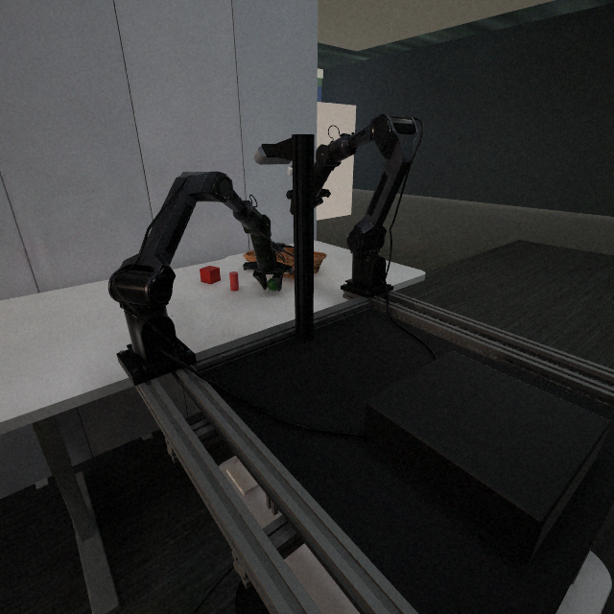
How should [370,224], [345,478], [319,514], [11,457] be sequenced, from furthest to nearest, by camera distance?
[11,457] > [370,224] > [345,478] > [319,514]

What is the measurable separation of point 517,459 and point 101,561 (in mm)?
1260

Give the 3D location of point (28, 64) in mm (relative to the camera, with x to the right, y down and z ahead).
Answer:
(-781, -679, 1003)

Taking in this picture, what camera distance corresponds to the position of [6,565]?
44.01 inches

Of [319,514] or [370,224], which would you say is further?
[370,224]

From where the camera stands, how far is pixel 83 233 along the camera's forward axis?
1217 mm

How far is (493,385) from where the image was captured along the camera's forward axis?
555mm

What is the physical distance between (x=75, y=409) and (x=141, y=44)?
1316mm

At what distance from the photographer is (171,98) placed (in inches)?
49.46

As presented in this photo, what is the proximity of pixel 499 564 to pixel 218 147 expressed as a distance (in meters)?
1.48

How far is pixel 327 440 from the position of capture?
0.54 m

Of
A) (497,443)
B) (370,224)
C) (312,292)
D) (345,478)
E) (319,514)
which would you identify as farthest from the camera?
(370,224)

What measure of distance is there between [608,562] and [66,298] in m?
1.90

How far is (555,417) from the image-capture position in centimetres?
48.8

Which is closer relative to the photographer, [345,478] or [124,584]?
[345,478]

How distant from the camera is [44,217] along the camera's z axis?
113.5 centimetres

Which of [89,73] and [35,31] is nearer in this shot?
[35,31]

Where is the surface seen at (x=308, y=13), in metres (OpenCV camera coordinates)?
(0.006, -1.202, 1.469)

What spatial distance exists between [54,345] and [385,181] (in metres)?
0.90

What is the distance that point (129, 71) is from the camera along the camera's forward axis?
115.9 cm

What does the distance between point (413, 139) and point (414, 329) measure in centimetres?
45.1

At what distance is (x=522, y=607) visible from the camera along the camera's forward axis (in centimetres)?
34.6

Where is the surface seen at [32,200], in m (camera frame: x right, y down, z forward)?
(-0.846, -0.329, 1.102)
